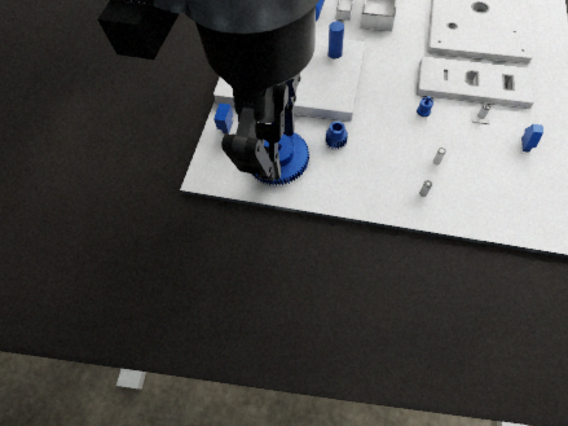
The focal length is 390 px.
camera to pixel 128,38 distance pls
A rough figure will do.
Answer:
around 23 cm
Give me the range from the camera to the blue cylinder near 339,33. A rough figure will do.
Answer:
around 40 cm
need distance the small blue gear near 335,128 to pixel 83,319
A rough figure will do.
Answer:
around 29 cm
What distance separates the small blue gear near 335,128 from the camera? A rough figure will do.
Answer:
around 39 cm
